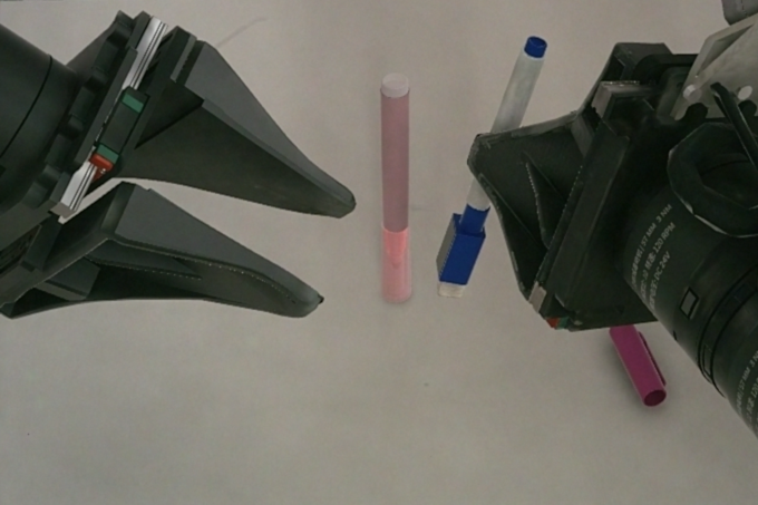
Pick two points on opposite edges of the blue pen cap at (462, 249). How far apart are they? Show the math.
Actual span ≈ 1.5 cm
Opposite edges: (442, 242), (479, 256)
Span in the image = √((479 − 442)² + (256 − 242)²) = 40 px
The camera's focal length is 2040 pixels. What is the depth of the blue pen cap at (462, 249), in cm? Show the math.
Distance from the camera = focal length × actual span / span in the image = 2040 × 1.5 / 40 = 76.5 cm
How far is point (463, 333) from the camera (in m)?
0.887
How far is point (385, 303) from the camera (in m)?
0.902
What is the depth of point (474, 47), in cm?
104.6
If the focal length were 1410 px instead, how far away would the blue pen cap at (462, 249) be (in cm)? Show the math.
Distance from the camera = focal length × actual span / span in the image = 1410 × 1.5 / 40 = 52.9 cm
